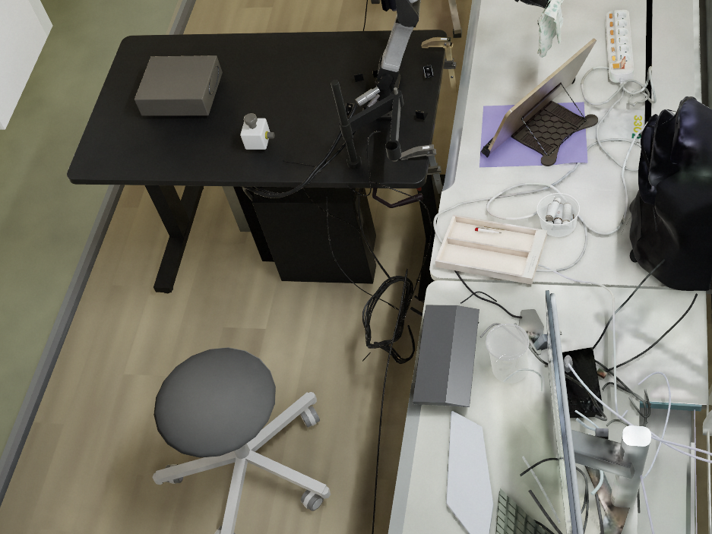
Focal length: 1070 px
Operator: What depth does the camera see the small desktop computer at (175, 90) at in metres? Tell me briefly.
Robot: It's 3.55m away.
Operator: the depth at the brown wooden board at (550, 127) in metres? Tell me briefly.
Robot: 3.33m.
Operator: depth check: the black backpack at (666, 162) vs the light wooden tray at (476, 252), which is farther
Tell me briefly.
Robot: The light wooden tray is the farther one.
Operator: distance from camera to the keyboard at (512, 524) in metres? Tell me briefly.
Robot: The depth is 2.57m.
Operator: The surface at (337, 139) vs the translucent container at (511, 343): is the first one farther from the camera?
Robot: yes
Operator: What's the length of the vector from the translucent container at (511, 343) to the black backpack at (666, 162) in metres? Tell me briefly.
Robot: That's roughly 0.59m.
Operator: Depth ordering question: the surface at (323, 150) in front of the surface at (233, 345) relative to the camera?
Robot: yes
